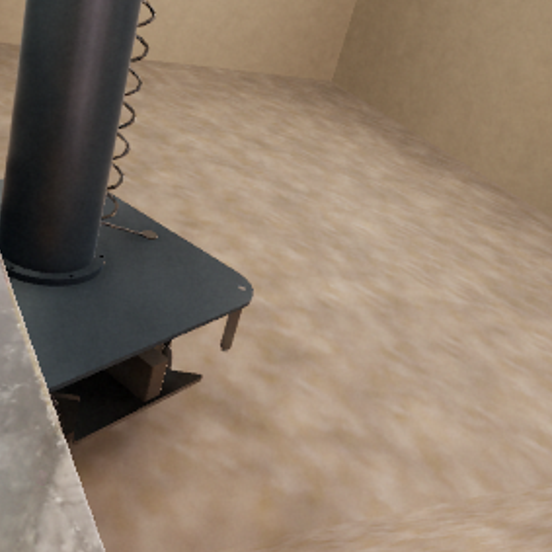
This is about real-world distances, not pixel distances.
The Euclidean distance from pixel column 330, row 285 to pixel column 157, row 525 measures 92 centimetres.
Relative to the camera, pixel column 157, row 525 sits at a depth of 110 centimetres.
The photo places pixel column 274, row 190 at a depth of 237 centimetres.
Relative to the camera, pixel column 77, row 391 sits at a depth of 110 centimetres.
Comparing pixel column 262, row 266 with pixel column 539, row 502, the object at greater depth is pixel column 262, row 266.
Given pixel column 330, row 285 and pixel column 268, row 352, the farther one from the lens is pixel column 330, row 285.
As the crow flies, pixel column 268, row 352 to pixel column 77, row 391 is 55 centimetres.
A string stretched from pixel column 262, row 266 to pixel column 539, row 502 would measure 82 centimetres.
